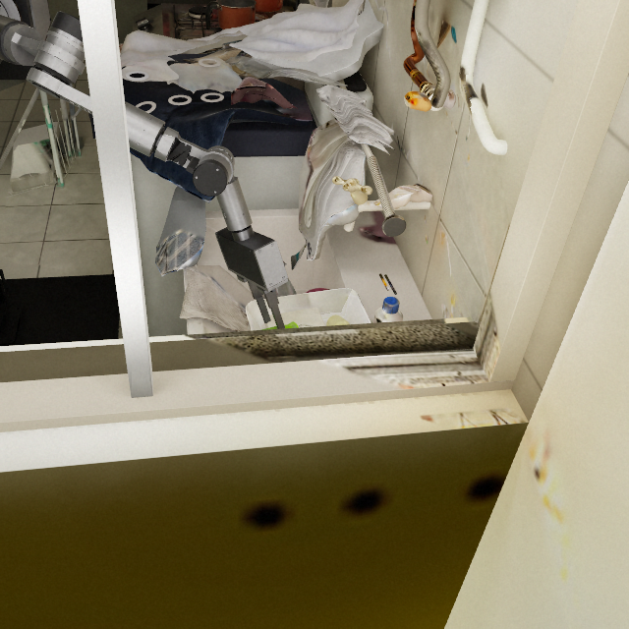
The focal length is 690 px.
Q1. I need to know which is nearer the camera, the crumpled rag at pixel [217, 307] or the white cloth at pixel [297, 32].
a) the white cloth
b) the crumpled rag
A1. b

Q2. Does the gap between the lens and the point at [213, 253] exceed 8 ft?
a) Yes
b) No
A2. b

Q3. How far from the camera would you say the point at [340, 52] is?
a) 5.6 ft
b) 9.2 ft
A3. a

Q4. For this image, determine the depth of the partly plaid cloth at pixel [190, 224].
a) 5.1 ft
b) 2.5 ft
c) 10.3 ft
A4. a

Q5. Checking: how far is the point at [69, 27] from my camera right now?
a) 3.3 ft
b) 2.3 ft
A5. a

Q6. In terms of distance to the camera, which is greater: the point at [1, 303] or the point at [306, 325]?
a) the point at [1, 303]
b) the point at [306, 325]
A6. a

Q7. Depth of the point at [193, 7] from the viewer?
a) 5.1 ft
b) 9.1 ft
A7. b

